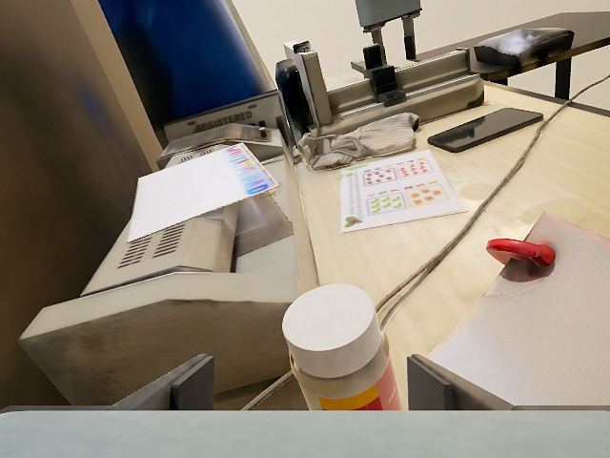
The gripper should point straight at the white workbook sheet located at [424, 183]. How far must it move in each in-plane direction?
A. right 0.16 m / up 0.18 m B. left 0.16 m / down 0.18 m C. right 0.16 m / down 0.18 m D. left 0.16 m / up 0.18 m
A.
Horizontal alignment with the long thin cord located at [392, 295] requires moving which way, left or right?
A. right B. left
A.
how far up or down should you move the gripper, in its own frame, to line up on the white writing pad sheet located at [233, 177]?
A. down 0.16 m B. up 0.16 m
B.
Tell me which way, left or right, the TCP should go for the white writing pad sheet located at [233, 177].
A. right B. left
B.
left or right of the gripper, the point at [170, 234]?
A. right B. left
B.
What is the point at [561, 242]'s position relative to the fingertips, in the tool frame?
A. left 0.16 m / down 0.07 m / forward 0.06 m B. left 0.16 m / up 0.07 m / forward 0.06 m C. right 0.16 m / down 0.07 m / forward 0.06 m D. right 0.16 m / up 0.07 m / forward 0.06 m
D.
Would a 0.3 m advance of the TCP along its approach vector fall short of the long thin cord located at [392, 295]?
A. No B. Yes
A.
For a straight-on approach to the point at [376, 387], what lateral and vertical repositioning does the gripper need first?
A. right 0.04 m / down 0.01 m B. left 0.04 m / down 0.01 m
A.
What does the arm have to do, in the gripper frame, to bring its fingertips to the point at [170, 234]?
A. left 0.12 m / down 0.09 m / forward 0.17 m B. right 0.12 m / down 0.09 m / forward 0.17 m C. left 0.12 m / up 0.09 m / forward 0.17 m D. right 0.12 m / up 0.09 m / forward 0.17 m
C.
